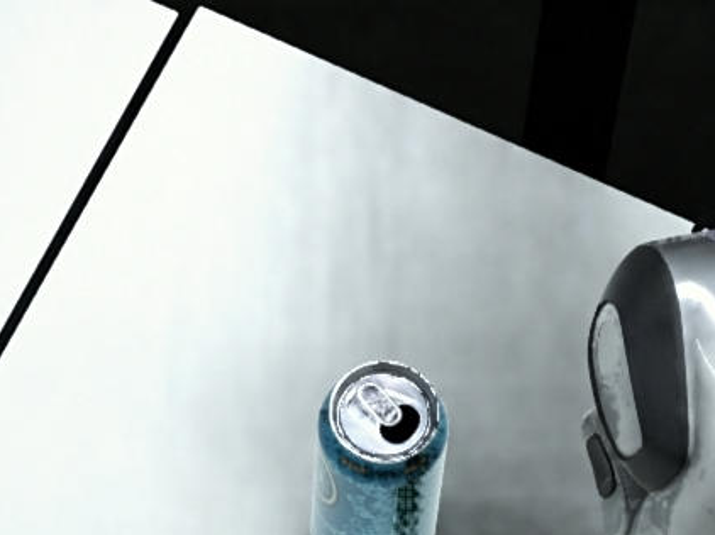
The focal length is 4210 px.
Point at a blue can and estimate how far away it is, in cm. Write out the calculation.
Pixel: (375, 430)
Endpoints: (313, 469), (442, 478)
Size in the image = √((442 - 313)² + (478 - 469)²) = 129 px
True size ≈ 6.5 cm
Depth = focal length · true size / size in the image = 4210 · 6.5 / 129 = 212.1 cm
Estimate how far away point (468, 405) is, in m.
2.242
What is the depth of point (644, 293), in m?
1.872
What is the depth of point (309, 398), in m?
2.241
